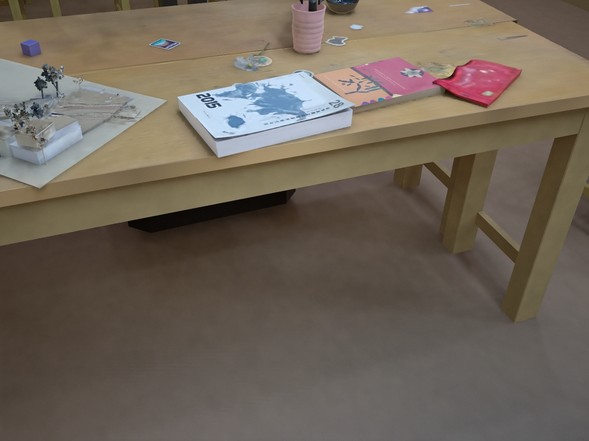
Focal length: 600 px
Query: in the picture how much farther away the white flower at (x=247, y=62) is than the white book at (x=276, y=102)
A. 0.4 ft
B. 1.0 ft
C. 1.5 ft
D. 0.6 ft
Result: D.
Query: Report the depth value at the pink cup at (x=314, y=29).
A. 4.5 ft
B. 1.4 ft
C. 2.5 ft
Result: A.
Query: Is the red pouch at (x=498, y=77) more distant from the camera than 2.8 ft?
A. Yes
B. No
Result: A.
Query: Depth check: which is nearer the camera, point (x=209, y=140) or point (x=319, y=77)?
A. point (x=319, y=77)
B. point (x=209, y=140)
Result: B.
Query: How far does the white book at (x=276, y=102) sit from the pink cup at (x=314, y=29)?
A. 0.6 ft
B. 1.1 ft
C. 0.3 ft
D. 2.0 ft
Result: B.
